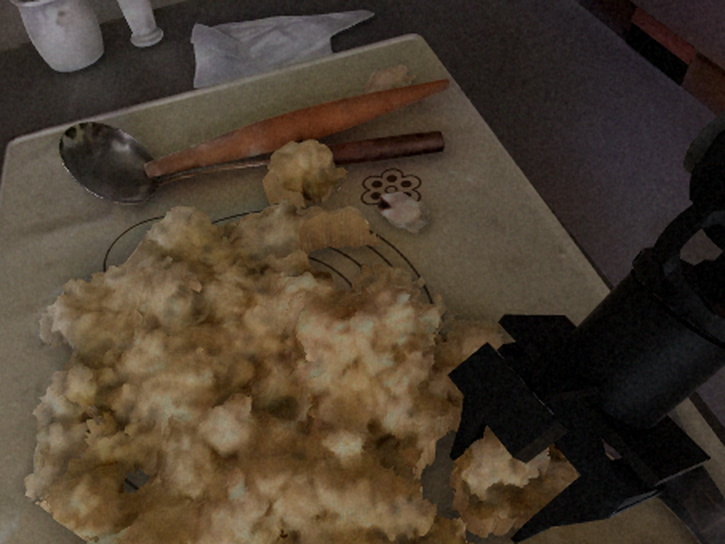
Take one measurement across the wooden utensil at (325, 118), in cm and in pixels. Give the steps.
True size ≈ 31.7 cm
Edge pixels: (145, 170), (449, 83)
Size in the image = √((449 − 145)² + (170 − 83)²) = 316 px
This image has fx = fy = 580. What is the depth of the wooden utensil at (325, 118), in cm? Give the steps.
Distance from the camera = focal length × true size / size in the image = 580 × 31.7 / 316 = 58.2 cm
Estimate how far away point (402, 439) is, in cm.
36.9
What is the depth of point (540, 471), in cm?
35.0
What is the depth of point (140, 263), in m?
0.46
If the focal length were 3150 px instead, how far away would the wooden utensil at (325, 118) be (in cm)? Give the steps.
Distance from the camera = focal length × true size / size in the image = 3150 × 31.7 / 316 = 316.0 cm
